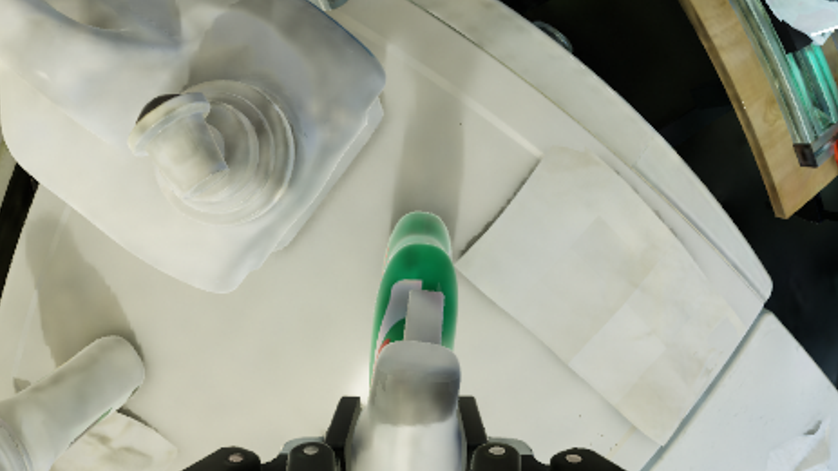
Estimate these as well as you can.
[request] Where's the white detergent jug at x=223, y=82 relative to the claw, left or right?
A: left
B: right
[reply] A
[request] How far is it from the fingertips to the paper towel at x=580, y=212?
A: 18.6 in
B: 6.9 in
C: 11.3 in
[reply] C
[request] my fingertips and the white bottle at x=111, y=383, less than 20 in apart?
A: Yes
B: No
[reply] A
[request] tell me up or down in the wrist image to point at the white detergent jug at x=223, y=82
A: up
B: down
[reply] A
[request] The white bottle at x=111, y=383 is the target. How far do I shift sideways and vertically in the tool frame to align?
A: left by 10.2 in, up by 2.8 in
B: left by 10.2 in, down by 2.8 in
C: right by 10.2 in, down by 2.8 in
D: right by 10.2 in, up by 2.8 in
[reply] B
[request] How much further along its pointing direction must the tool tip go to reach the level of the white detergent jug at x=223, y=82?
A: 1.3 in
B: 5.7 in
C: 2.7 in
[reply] A
